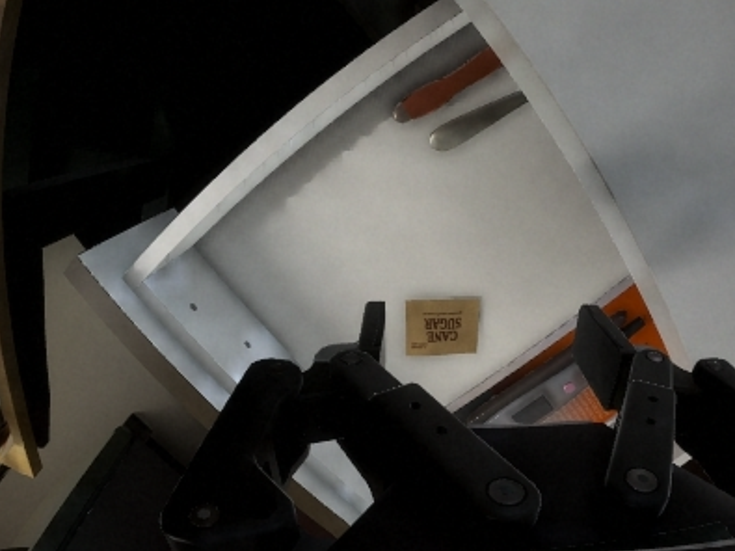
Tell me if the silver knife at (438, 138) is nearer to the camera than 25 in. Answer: yes
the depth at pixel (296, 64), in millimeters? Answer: 967 mm
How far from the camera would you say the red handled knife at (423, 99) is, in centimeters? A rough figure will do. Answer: 31 cm
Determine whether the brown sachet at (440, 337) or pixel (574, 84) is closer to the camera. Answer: pixel (574, 84)
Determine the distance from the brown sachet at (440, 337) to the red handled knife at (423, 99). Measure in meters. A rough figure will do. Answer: 0.19 m
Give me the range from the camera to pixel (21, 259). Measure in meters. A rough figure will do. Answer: 0.46 m
